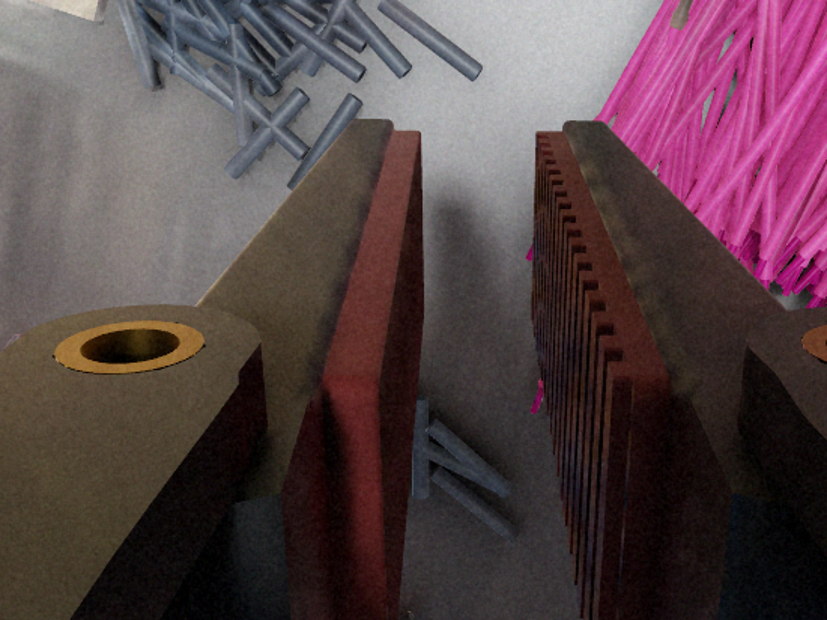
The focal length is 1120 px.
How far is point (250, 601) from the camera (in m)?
0.047
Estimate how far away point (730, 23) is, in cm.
17.9
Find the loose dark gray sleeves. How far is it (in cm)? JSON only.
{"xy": [205, 17], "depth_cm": 19.3}
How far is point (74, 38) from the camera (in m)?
0.200
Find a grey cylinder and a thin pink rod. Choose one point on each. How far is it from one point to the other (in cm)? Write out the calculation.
Grey cylinder: pixel (493, 516), depth ≈ 21.6 cm
Thin pink rod: pixel (805, 252), depth ≈ 17.4 cm
Gap in the image plane ≈ 6.6 cm
Depth gap = 21.6 - 17.4 = 4.2 cm
Distance = sqrt(gap in the image plane^2 + depth gap^2) = sqrt(6.6^2 + 4.2^2) = 7.8 cm
